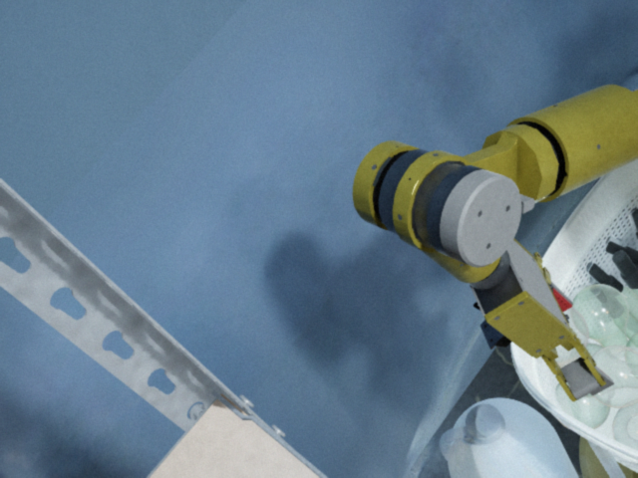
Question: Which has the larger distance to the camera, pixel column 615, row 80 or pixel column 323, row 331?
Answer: pixel column 615, row 80

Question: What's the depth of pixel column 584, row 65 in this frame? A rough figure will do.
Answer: ~136 centimeters

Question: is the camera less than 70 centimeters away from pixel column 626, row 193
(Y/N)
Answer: N

